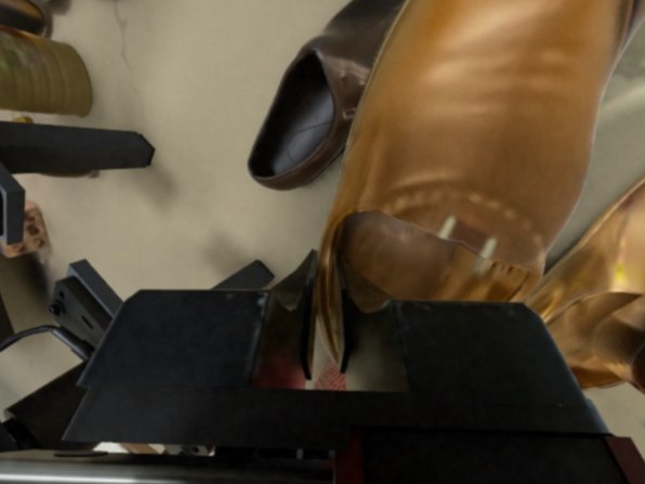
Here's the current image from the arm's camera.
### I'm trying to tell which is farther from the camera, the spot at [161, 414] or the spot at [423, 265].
spot at [423, 265]

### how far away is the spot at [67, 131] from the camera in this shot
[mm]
314

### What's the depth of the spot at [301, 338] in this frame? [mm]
82

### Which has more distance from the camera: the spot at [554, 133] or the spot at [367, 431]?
spot at [554, 133]

